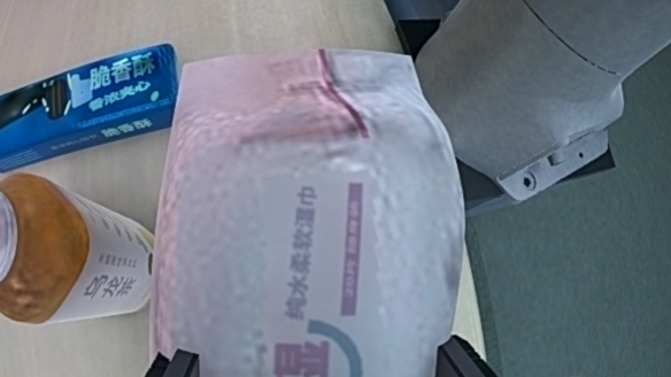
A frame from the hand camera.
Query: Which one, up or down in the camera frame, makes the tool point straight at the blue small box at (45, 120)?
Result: Up
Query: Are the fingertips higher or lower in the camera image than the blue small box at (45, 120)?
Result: Lower
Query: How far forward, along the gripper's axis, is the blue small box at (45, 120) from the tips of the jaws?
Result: 14.8 centimeters
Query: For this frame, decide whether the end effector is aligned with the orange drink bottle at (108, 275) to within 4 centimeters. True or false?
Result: False
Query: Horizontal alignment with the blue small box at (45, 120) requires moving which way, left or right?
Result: Left
